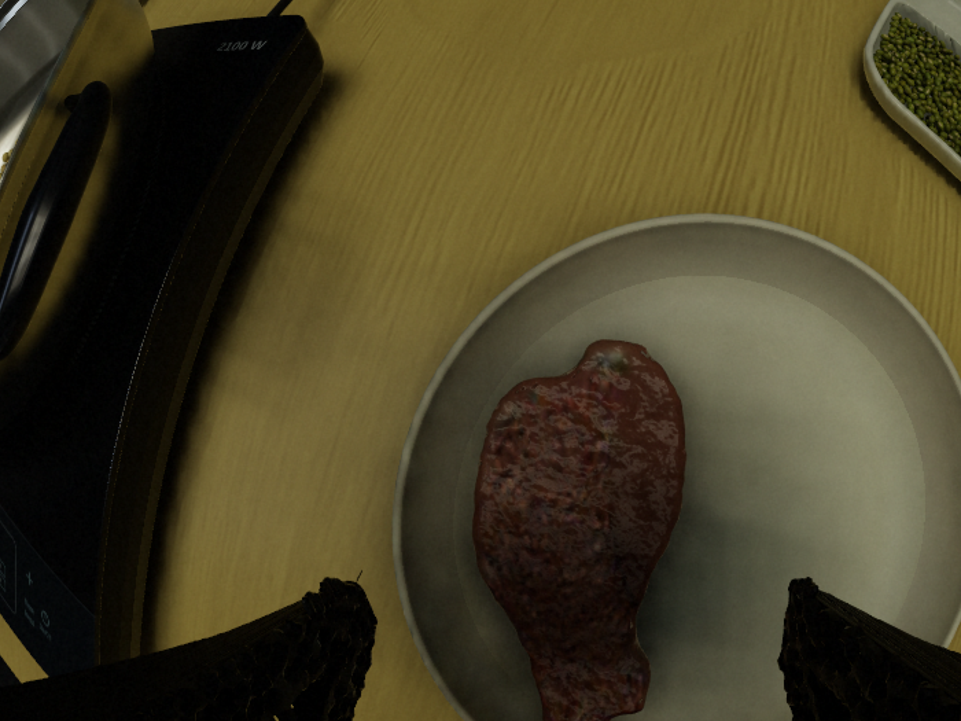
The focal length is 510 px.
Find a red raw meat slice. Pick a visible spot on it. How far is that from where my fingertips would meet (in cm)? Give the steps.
Where the fingertips would meet: at (572, 619), depth ≈ 9.1 cm
Red raw meat slice: at (556, 515), depth ≈ 16.4 cm
Forward = object depth − fingertip depth = 16.4 − 9.1 = 7.3 cm
Right of the fingertips ≈ -0.3 cm
Down from the fingertips ≈ -0.1 cm
Total distance = √(forward² + right² + down²) = √(7.3² + (-0.3)² + (-0.1)²) = 7.3 cm
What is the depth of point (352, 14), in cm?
22.2
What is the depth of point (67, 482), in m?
0.144
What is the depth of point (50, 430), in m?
0.148
